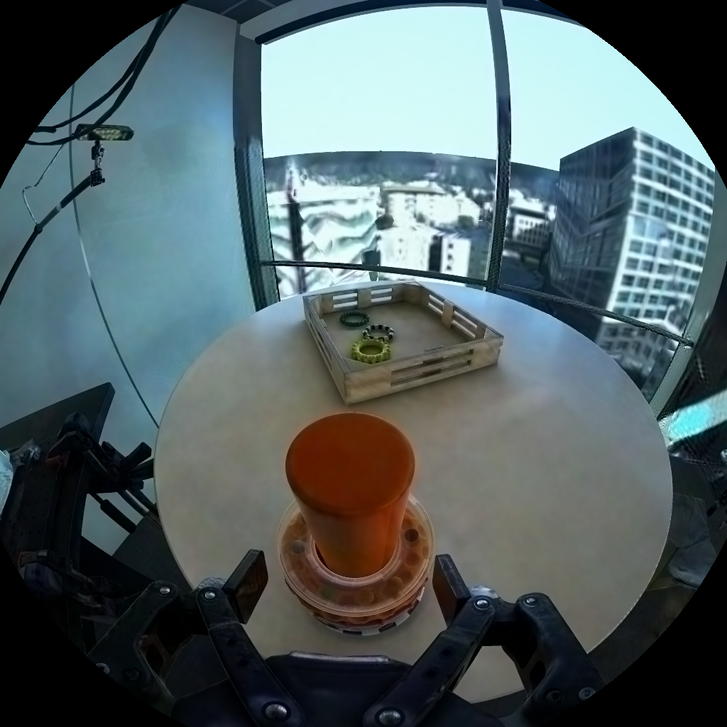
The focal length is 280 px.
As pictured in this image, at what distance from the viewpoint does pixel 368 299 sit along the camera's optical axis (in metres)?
0.625

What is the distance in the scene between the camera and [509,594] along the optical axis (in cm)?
16.1

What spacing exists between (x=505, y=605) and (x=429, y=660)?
0.045 m

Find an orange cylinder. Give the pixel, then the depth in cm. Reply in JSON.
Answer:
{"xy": [363, 506], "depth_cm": 6.5}

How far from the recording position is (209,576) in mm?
177

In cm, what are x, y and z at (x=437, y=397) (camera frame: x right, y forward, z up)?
(10.7, 38.8, -4.8)

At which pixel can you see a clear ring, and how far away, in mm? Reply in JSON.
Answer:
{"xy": [311, 574], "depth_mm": 100}

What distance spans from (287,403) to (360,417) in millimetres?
309

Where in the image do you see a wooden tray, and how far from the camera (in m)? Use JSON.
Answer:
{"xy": [419, 328], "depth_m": 0.553}

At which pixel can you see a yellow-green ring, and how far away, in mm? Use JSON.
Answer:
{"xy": [363, 358], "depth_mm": 450}

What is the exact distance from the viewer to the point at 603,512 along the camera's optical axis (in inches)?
7.99

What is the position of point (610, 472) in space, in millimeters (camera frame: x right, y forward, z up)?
(328, 244, -144)

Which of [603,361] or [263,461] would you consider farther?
[603,361]

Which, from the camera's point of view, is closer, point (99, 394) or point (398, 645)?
point (398, 645)

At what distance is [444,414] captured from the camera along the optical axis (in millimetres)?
358

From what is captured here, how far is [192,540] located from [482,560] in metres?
0.283

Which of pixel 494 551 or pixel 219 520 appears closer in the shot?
pixel 494 551

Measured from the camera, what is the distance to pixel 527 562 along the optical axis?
18.3 cm

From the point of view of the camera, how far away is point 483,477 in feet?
0.895

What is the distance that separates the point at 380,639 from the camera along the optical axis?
143 mm

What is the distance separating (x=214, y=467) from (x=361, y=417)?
282 millimetres
